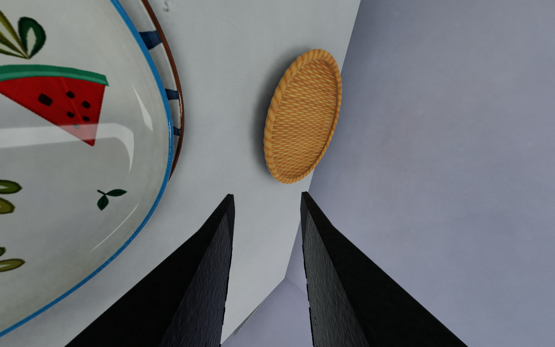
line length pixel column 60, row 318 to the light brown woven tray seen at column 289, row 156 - 27.4 cm
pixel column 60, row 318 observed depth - 12.5 cm
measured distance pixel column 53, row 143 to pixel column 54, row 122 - 1.1 cm
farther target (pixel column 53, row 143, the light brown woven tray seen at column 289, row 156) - The light brown woven tray seen at column 289, row 156
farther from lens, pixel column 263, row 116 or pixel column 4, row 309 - Pixel column 263, row 116
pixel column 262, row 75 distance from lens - 18.4 cm
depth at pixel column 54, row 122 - 8.1 cm
